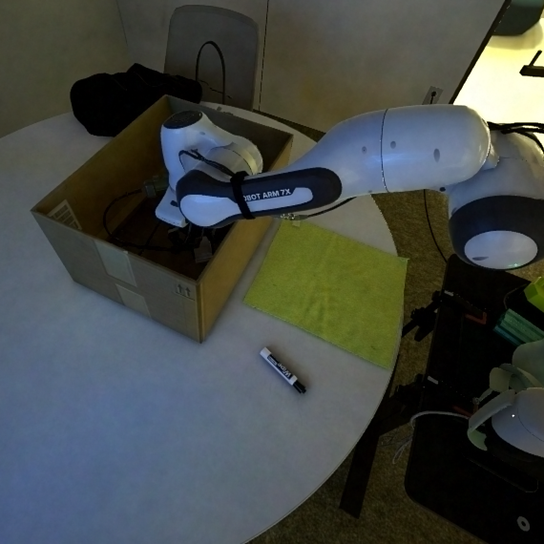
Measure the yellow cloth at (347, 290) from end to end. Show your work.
Real span: about 35.9 cm
Edges: (267, 253), (400, 315)
Span in the image = sqrt((400 - 267)^2 + (315 - 253)^2) = 147 px
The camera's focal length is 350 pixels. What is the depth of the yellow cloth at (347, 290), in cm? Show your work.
Depth = focal length * real span / span in the image = 350 * 35.9 / 147 = 85.5 cm
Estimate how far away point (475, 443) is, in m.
0.604
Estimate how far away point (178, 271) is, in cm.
87.3
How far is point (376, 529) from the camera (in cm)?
115.1
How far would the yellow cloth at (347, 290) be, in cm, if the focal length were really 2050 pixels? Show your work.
Depth = focal length * real span / span in the image = 2050 * 35.9 / 147 = 500.6 cm
